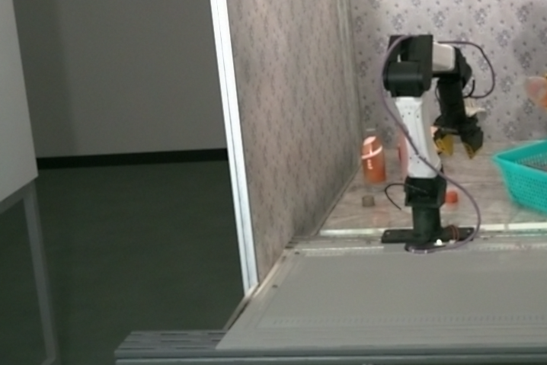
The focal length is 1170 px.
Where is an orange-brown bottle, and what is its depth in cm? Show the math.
Position in the image: (369, 159)
Edge pixels: (370, 128), (376, 191)
Span in pixels = √((376 − 370)² + (191 − 128)²) = 63 px
Physical span ≈ 15.8 cm
Distance from the camera = focal length × physical span / span in pixels = 1170 × 15.8 / 63 = 293.4 cm
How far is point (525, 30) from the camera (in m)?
3.237
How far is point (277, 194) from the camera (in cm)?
254.9
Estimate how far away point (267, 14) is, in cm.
256.0
